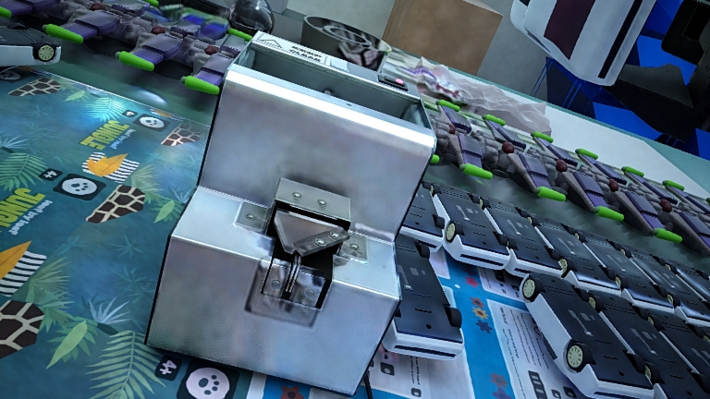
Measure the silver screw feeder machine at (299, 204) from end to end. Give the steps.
Real size ≈ 20.7 cm
Edge pixels: (259, 372), (335, 57)
Size in pixels = sqrt((335 - 259)^2 + (372 - 57)^2) = 324 px
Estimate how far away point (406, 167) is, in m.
0.30
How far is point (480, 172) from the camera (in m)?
0.66
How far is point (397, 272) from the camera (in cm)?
29.8
